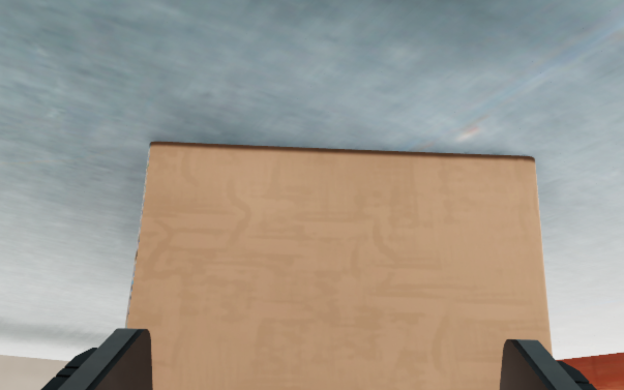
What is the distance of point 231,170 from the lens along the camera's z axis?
0.624 feet

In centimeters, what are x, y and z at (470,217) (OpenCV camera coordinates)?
(5.0, 0.7, 18.4)

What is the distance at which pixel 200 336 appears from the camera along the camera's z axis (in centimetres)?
16.8

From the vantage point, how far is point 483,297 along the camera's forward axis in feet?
0.57

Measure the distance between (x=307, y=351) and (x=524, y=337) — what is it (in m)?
0.06

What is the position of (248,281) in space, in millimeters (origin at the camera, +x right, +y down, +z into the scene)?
(-19, 26, 176)

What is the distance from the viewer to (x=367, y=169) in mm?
190

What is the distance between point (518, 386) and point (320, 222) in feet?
0.26

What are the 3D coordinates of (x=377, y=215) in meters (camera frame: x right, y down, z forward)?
(0.021, 0.007, 0.185)

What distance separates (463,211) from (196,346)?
91 millimetres

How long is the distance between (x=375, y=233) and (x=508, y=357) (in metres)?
0.06

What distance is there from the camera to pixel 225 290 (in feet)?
0.57

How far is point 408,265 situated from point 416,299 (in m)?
0.01

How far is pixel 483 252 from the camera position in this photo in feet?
0.59

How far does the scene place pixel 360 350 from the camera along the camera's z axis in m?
0.17

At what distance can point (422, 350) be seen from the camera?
6.64 inches

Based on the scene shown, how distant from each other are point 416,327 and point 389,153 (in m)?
0.06

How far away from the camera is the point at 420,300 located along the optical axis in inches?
6.87
